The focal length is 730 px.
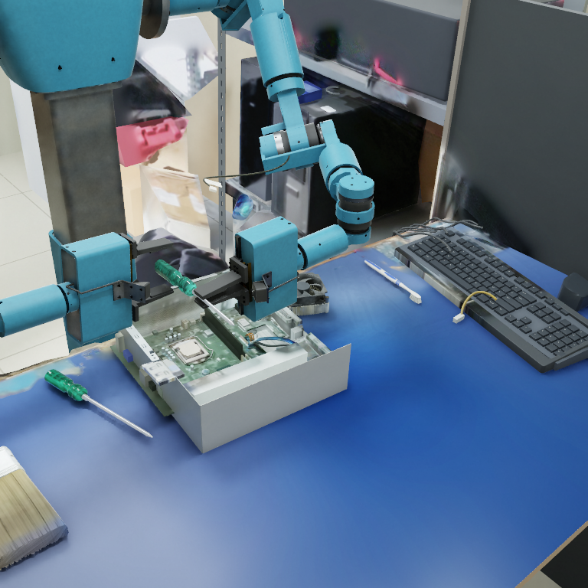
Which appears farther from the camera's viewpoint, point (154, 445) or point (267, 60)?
point (267, 60)

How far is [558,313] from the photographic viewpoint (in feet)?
4.439

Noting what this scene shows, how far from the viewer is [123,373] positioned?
1211 millimetres

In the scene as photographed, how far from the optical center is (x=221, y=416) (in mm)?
1051

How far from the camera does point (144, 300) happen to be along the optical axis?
1037mm

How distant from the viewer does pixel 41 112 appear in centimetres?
138.0

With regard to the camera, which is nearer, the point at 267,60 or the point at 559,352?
the point at 559,352

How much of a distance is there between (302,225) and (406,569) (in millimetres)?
1341

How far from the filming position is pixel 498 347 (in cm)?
130.5

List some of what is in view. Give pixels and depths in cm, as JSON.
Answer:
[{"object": "green handled screwdriver", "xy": [172, 277], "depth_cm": 108.4}]

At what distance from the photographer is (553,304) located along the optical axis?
1.368 meters

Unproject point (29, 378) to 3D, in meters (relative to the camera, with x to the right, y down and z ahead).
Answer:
(-0.433, 0.139, 1.192)

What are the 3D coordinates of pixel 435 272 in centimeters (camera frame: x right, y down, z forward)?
(28.6, -4.3, 147.1)

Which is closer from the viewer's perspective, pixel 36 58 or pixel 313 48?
pixel 36 58

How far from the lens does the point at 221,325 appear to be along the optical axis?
4.117 feet

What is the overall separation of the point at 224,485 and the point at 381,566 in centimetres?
24.2

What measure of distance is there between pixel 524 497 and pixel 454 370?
277 mm

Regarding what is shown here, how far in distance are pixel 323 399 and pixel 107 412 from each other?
0.338m
